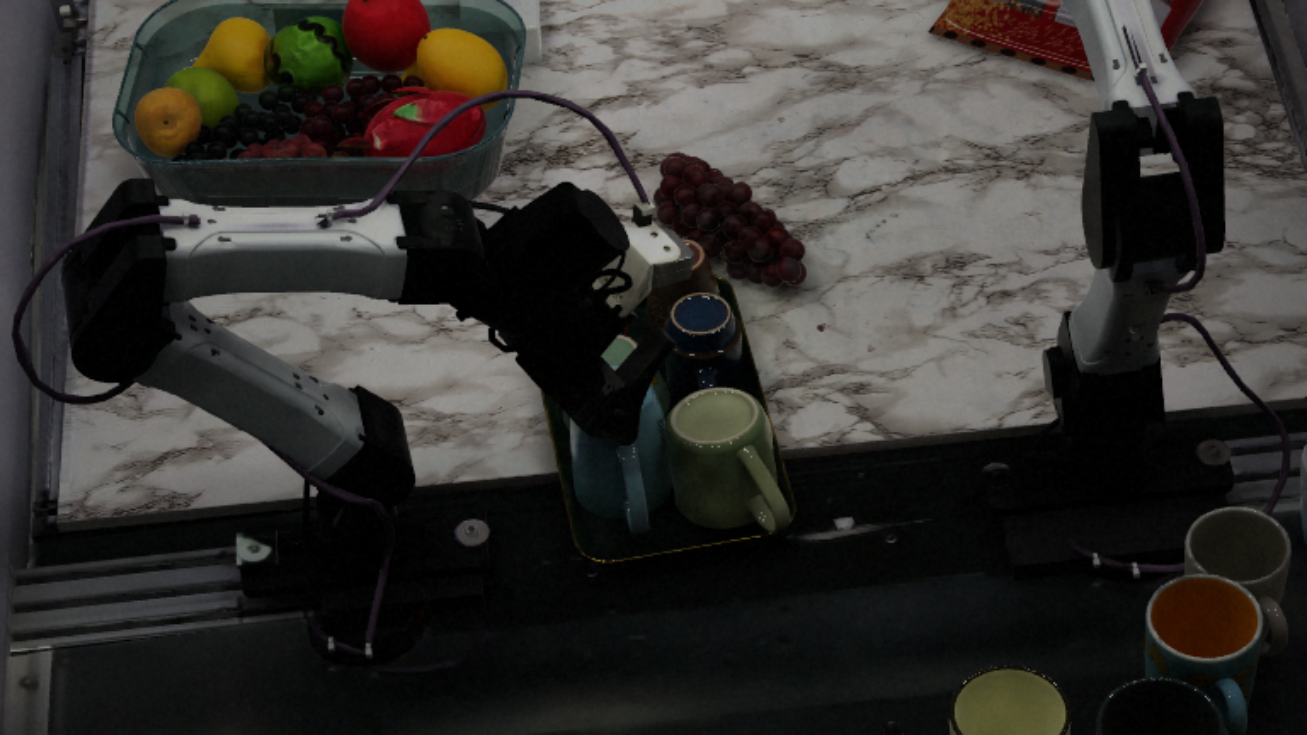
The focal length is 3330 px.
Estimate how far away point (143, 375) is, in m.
2.475
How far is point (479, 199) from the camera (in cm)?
302.7
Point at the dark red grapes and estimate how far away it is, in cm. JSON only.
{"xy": [700, 184], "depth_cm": 296.6}
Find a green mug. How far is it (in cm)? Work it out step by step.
Location: (725, 494)
Edge pixels: (708, 388), (736, 527)
Apparent size = √((736 - 708)² + (527 - 388)²) = 142 px
Physical size ≈ 11.5 cm
Depth = focal length × physical size / apparent size = 3330 × 11.5 / 142 = 269.7 cm
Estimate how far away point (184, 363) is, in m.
2.479
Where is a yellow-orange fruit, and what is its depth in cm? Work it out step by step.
Location: (164, 123)
Edge pixels: (144, 144), (192, 97)
Apparent size = √((192 - 144)² + (144 - 97)²) = 67 px
Physical size ≈ 6.0 cm
Depth = focal length × physical size / apparent size = 3330 × 6.0 / 67 = 298.2 cm
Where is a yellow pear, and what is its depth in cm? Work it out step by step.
Location: (234, 58)
Edge pixels: (228, 81), (261, 25)
Apparent size = √((261 - 228)² + (81 - 25)²) = 65 px
Physical size ≈ 6.3 cm
Depth = focal length × physical size / apparent size = 3330 × 6.3 / 65 = 322.8 cm
